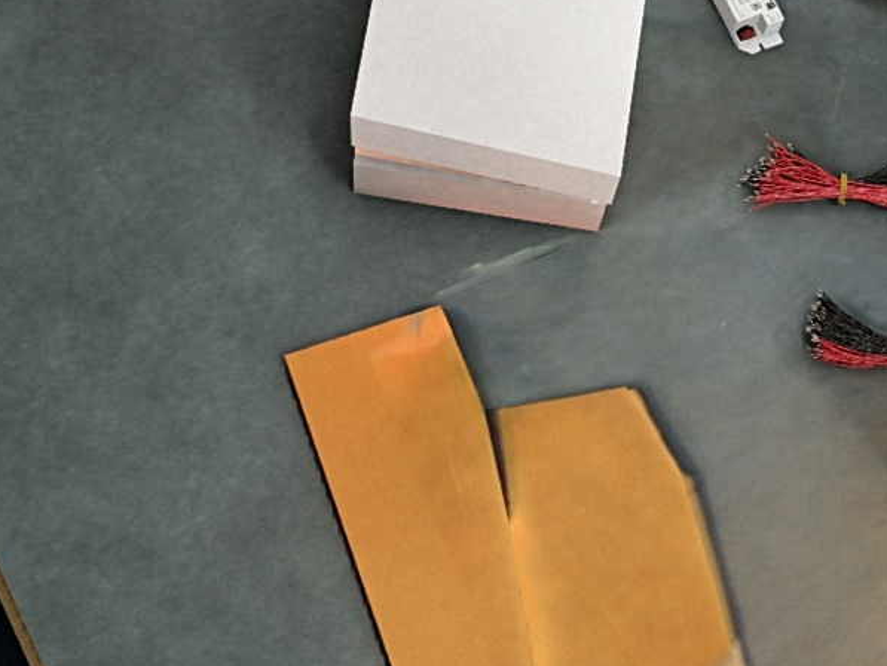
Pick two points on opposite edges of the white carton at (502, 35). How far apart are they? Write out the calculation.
Real span ~ 21.2 cm
Edges: (371, 6), (635, 65)
Span in pixels = sqrt((635 - 371)**2 + (65 - 6)**2) = 271 px
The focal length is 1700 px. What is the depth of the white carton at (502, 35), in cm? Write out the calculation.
Depth = focal length * real span / span in pixels = 1700 * 21.2 / 271 = 133.0 cm
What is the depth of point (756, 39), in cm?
151.5
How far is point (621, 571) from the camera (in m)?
1.370
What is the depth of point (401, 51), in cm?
132.2
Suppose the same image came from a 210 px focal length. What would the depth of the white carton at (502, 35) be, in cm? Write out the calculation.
Depth = focal length * real span / span in pixels = 210 * 21.2 / 271 = 16.4 cm
